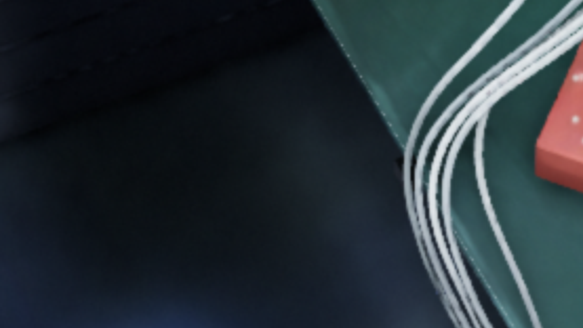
### The surface at (318, 104) closer than 1 metre to the lens? Write 1 for yes and 0 for no.
0

### Of the surface at (207, 66) and the surface at (411, 57), which lies nearer to the camera?
The nearer one is the surface at (411, 57).

### Is the distance from the camera to the surface at (131, 186) greater than the distance to the surface at (474, 314)? Write 1 for yes and 0 for no.
1

### Based on this photo, what's the distance between the surface at (474, 314) and the surface at (207, 66) (m)?
roughly 0.98 metres

### The surface at (293, 123) and the surface at (131, 186): distance (m)?
Approximately 0.15 metres.

### For this image, is the surface at (344, 284) less than 5 metres away from the camera? Write 1 for yes and 0 for no.
1

### what is distance of the surface at (293, 123) to the camera
Report lengths in m.
Its depth is about 2.28 metres.

